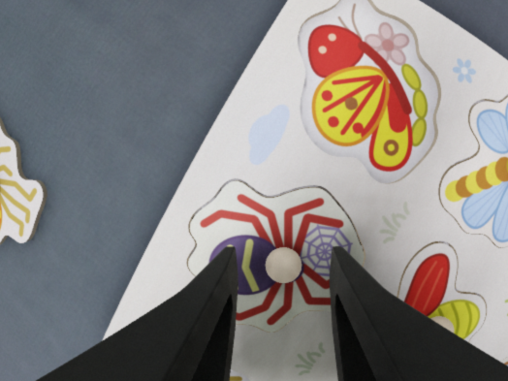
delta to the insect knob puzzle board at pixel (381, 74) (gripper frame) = right: 4 cm, up: 5 cm, forward: 5 cm
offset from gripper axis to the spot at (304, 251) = right: 1 cm, down: 1 cm
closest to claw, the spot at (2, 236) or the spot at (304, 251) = the spot at (304, 251)
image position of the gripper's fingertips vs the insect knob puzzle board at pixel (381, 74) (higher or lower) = lower
